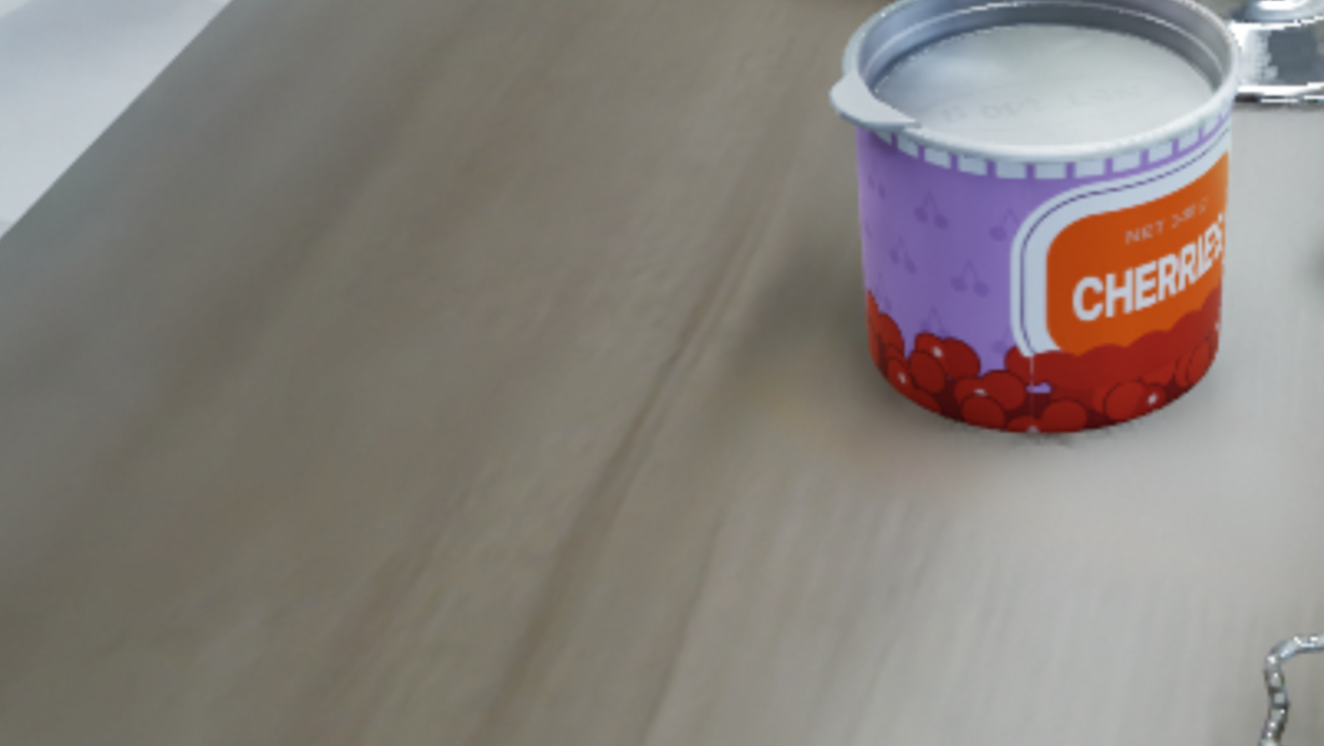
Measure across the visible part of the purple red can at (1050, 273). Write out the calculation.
Actual size ≈ 6.1 cm
Endpoints: (865, 285), (1224, 263)
Size in pixels = √((1224 − 865)² + (285 − 263)²) = 360 px
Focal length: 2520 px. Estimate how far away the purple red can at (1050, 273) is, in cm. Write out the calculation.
Depth = focal length × actual size / size in pixels = 2520 × 6.1 / 360 = 42.7 cm
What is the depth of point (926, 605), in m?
0.389
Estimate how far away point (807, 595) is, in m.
0.392
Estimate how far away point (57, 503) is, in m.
0.417
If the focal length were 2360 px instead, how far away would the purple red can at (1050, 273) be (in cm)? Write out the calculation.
Depth = focal length × actual size / size in pixels = 2360 × 6.1 / 360 = 40.0 cm
